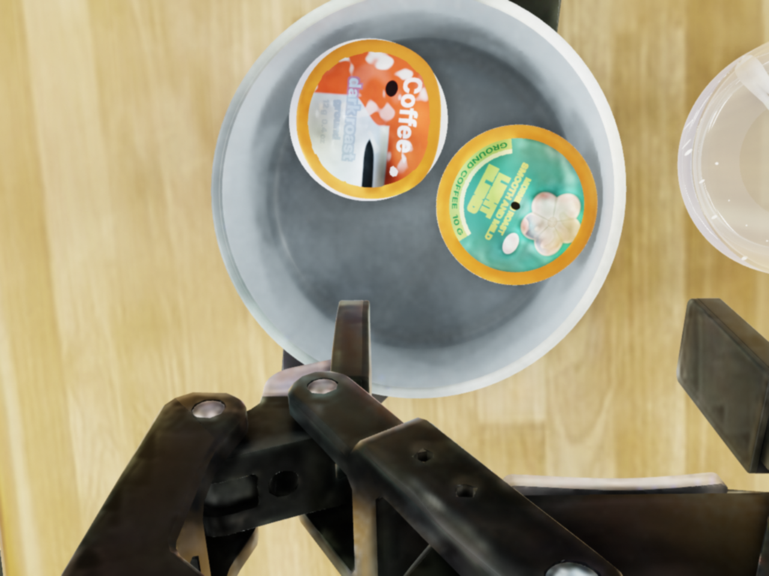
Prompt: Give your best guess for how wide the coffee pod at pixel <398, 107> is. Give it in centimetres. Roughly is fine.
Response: That'd be about 5 cm.

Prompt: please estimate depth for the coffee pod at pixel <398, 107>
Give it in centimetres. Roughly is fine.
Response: The coffee pod at pixel <398, 107> sits about 22 cm away.

